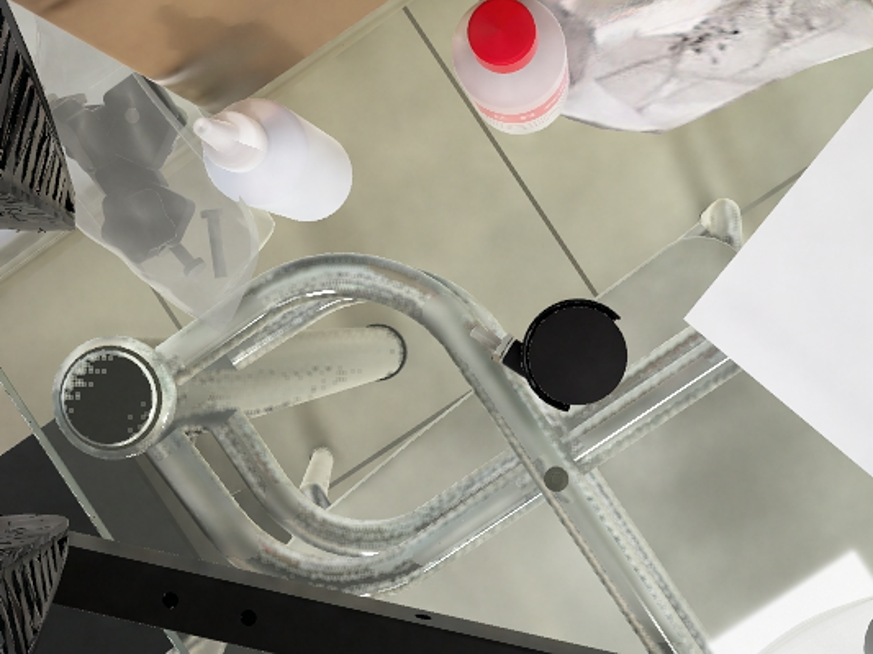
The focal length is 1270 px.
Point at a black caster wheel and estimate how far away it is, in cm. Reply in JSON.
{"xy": [585, 348], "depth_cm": 49.3}
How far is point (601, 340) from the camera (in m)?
0.493
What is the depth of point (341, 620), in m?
0.511
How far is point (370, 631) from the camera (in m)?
0.511
